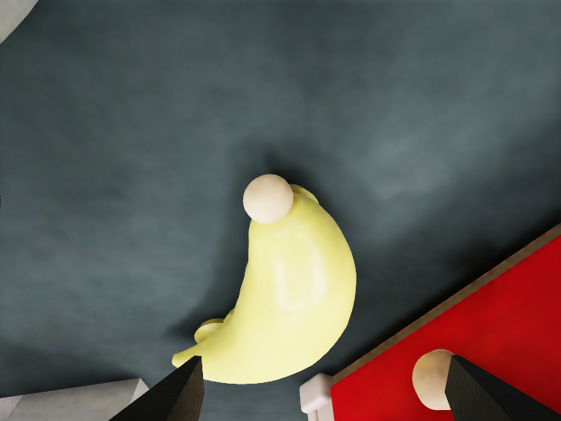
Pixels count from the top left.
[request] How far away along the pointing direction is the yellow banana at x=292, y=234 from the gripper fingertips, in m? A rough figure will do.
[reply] Around 0.03 m.
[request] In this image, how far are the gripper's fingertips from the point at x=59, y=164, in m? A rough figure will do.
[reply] Around 0.09 m.
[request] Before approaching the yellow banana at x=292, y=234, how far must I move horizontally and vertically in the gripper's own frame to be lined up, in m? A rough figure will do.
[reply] 0.01 m to the left / 0.02 m up.
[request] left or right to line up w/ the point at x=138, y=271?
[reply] Left.
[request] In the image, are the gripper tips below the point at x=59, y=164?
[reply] Yes.
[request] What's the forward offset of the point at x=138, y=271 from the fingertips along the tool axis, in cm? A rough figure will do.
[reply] Around 5 cm.
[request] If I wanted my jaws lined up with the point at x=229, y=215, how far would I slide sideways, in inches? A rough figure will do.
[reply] 1 in to the left.
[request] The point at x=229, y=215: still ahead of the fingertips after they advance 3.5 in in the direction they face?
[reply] No.
